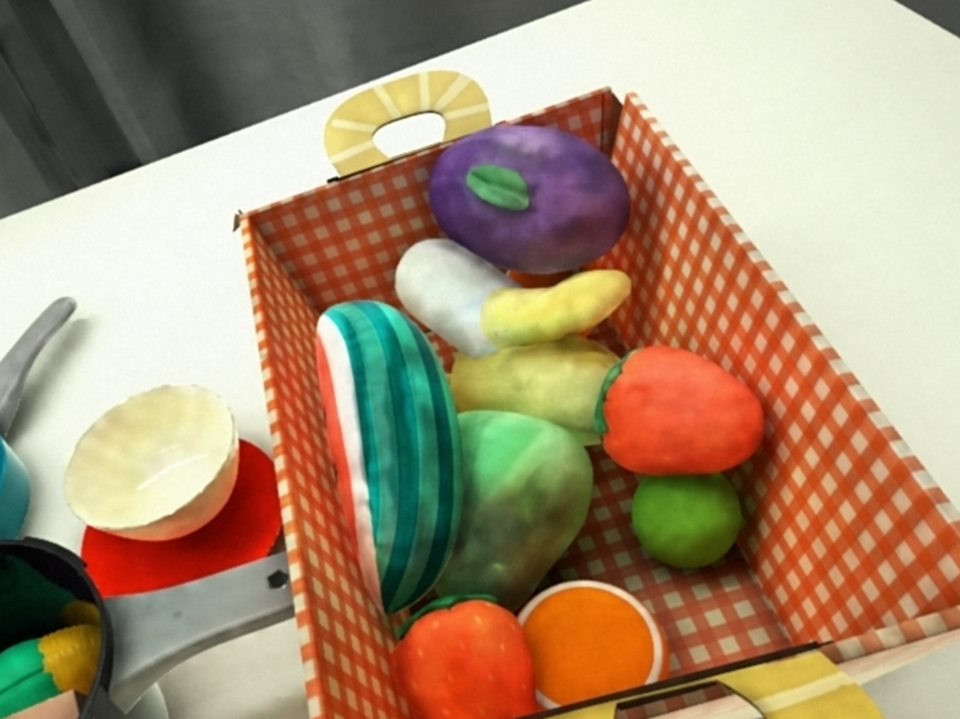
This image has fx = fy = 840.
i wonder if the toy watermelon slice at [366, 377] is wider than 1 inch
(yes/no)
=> Yes
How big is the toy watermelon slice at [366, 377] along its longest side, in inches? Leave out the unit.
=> 4.5
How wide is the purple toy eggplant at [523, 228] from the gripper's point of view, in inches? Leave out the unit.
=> 3.2
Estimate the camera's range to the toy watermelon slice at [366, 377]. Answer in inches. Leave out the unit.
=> 11.5
